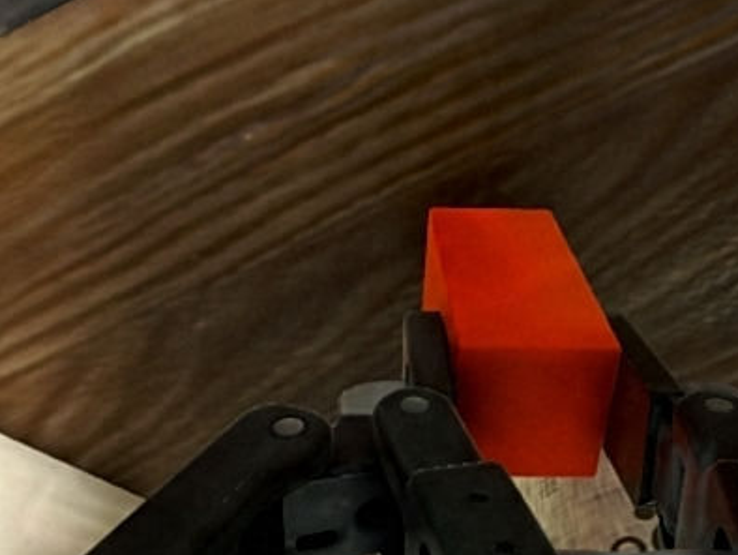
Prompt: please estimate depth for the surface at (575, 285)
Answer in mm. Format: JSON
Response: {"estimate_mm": 164}

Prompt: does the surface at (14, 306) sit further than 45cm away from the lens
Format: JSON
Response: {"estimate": false}

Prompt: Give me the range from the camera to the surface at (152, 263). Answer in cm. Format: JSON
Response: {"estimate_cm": 23.1}

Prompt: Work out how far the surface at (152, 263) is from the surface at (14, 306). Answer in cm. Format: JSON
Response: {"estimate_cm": 4.2}

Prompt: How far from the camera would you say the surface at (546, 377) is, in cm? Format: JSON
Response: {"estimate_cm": 14.8}

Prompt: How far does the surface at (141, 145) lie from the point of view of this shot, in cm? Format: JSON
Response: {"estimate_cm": 21.5}

